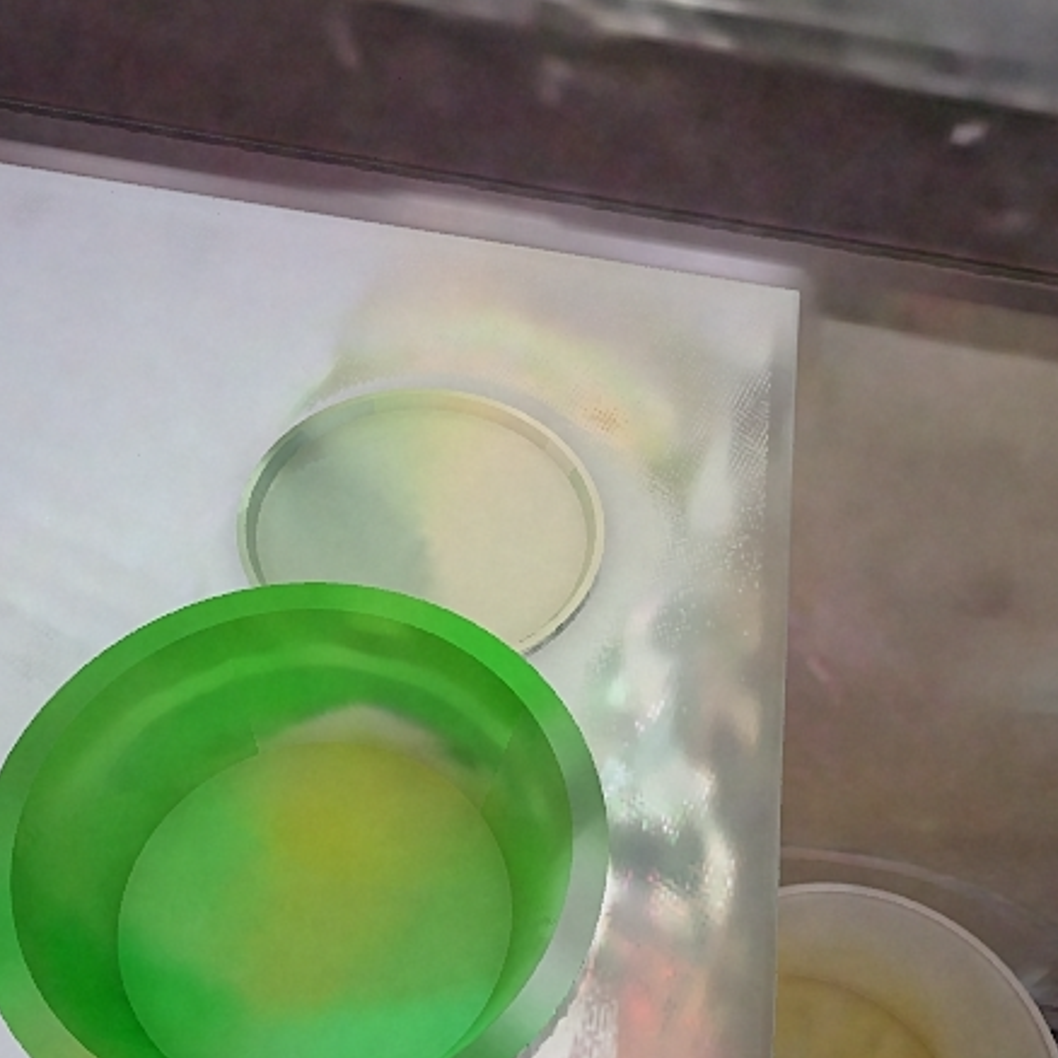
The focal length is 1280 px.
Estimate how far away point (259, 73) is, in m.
0.49
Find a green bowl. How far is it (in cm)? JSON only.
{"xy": [187, 832], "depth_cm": 36.5}
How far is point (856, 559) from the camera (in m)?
0.69
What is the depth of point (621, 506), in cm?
47.1
